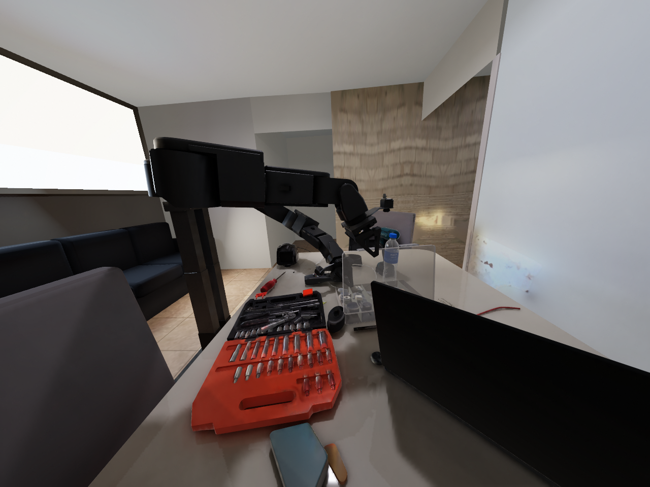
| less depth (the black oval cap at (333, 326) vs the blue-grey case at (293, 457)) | The blue-grey case. |
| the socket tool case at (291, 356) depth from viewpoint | 426 millimeters. |
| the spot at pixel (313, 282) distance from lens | 803 millimeters. |
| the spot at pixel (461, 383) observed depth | 274 millimeters. |
